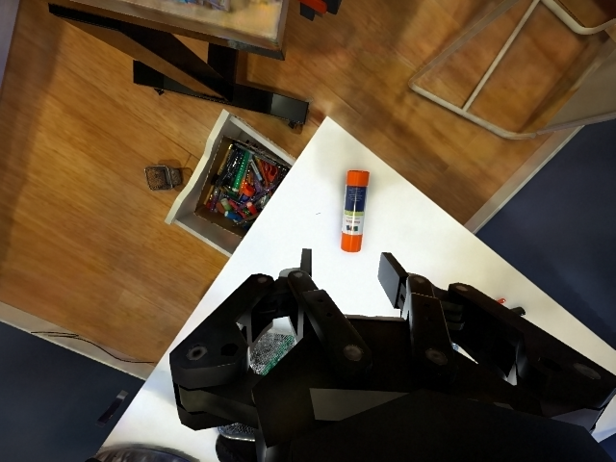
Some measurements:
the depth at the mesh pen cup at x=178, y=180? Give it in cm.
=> Close to 101.2 cm.
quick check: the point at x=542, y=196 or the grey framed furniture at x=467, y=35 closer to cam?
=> That would be the grey framed furniture at x=467, y=35.
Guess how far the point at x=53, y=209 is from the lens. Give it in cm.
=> That's 111.1 cm.
